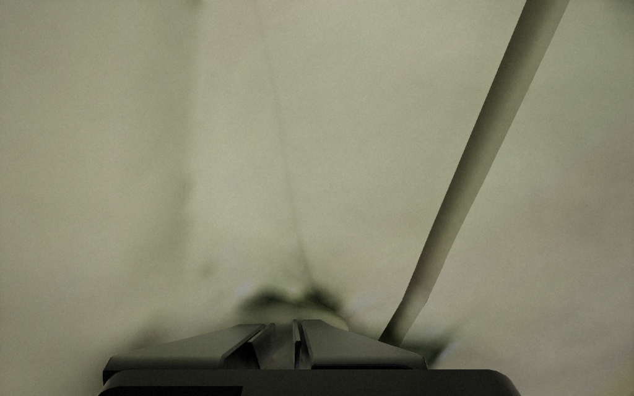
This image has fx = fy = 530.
**Question:** How far off is the surface at [172, 331] from whoever took this picture? Reply in plain English.
**Answer:** It's about 5.3 inches away.

**Question:** How far off is the surface at [470, 96] from whoever took this picture? Reply in plain English.
**Answer:** It's about 4.9 inches away.

**Question:** How far off is the surface at [345, 47] from whoever took this picture? Reply in plain English.
**Answer:** It's about 4.9 inches away.

**Question:** How far off is the surface at [233, 333] from whoever took this picture? Reply in plain English.
**Answer:** It's about 4.9 inches away.

